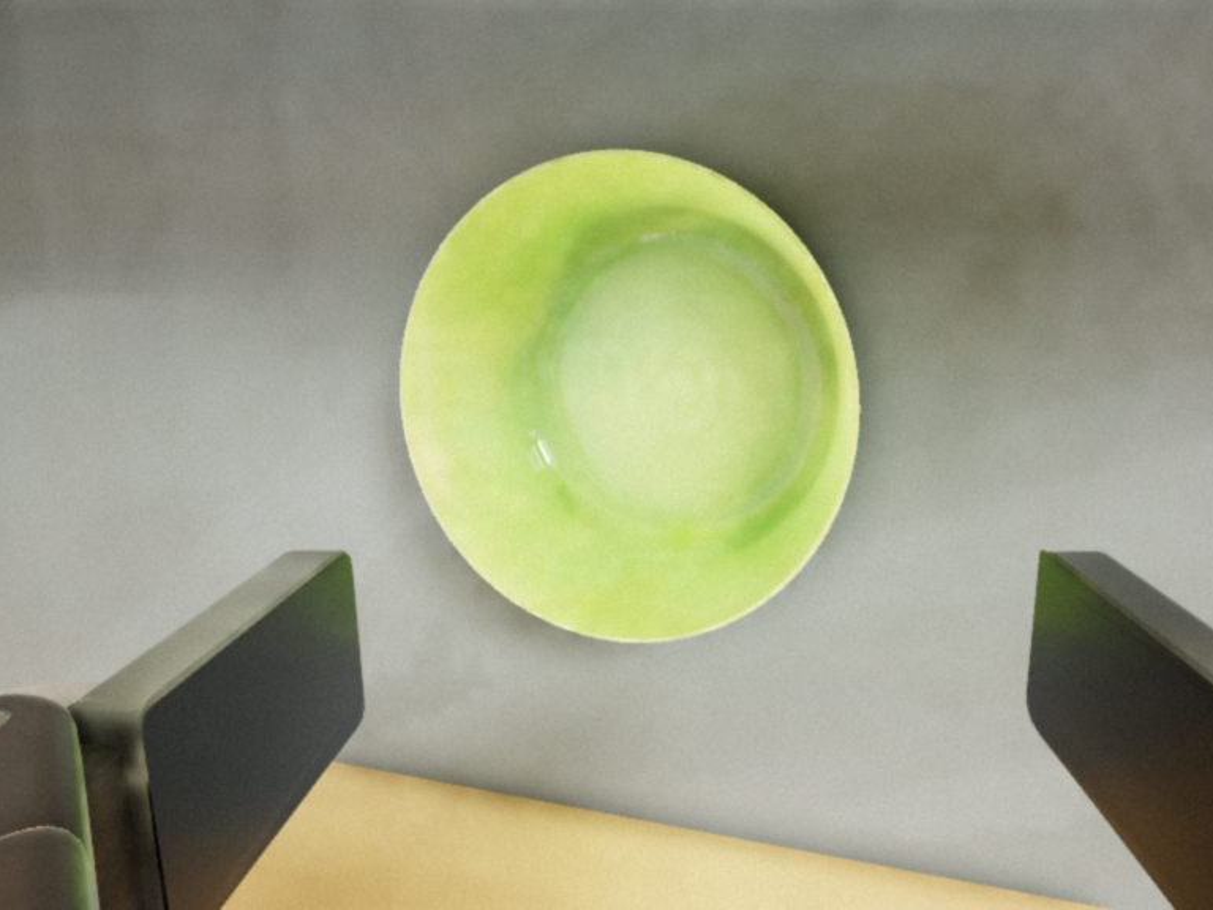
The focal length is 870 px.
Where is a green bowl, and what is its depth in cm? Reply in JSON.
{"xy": [706, 364], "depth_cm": 25.0}
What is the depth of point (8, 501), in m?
0.344
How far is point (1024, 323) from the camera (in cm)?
22.4
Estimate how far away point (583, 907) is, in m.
0.245
